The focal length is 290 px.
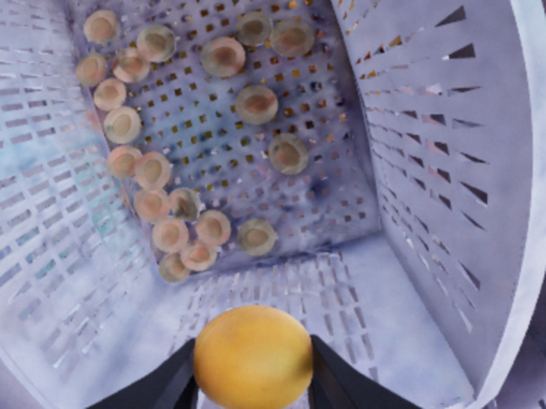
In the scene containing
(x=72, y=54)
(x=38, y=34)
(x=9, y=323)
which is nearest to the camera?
(x=9, y=323)

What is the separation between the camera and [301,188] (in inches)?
14.23

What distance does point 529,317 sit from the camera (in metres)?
0.10

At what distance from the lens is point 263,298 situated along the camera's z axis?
1.050 ft

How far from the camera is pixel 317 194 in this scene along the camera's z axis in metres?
0.36

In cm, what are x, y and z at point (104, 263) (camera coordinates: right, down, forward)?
(-19.1, 6.5, 29.2)

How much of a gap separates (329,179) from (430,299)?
0.19m

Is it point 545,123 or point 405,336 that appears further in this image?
point 405,336

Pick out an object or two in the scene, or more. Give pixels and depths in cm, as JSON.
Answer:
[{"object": "apricot", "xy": [267, 358], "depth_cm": 8.1}, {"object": "white crate", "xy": [417, 351], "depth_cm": 19.4}]

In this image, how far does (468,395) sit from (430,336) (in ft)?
0.23

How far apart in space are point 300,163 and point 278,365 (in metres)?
0.28

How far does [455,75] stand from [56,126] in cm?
35.5

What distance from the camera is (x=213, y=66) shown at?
0.29 m

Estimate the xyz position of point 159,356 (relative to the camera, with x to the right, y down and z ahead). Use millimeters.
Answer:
(-117, 158, 261)

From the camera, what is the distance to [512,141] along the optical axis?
88 mm

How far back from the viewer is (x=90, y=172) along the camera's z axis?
303 mm

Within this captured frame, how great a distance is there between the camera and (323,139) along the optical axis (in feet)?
1.12

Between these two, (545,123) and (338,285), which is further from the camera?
(338,285)
